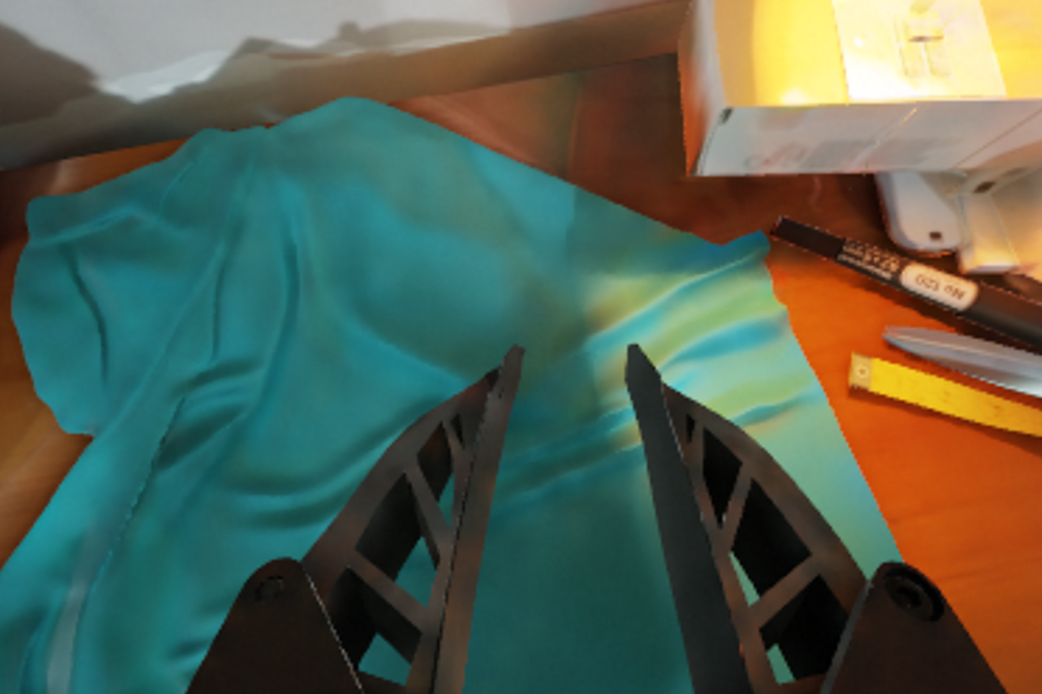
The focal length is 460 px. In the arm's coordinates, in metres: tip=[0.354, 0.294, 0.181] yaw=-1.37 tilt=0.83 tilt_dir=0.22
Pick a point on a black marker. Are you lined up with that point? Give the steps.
Black marker: at (889, 270)
Where the gripper would land, going straight down: (560, 380)
Gap right in the picture ≈ 0.171 m
Gap up in the picture ≈ 0.055 m
Picture right, in the arm's axes = (cos(yaw), sin(yaw)) = (cos(-1.37), sin(-1.37)) = (0.199, -0.980)
Picture up, in the arm's axes = (-sin(yaw), cos(yaw)) = (0.980, 0.199)
Move = gap right × picture right + gap up × picture up = 0.171 × (0.199, -0.980) + 0.055 × (0.980, 0.199) = (0.088, -0.157) m
Goal = tip + move = (0.354, 0.294) + (0.088, -0.157) = (0.442, 0.137) m
Length of the move = √(0.088² + (-0.157)²) = 0.180 m
Lined up (within 0.02 m)? 0.180 ≥ 0.02, so no
